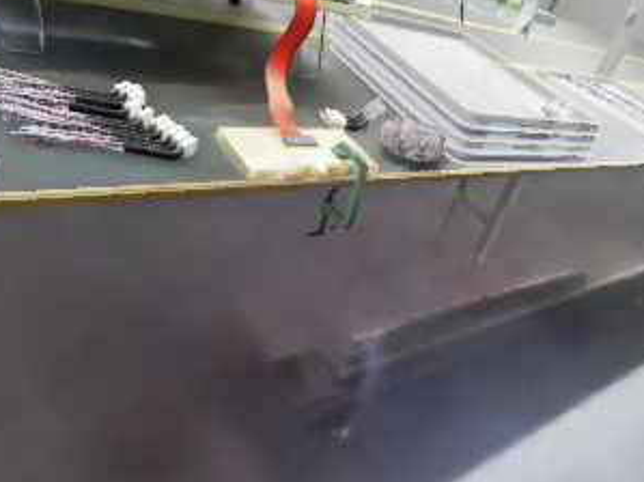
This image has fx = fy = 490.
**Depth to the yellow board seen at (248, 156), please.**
48.1 cm.

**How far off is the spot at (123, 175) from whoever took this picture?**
43.5 cm.

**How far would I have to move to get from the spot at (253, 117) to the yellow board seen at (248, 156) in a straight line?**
10.9 cm.

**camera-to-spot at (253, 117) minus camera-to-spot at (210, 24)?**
-21.1 cm.

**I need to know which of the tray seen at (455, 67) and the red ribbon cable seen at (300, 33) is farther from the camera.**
The tray.

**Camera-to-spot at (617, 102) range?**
110.8 cm.

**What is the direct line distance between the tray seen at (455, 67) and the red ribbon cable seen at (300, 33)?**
32.3 cm.

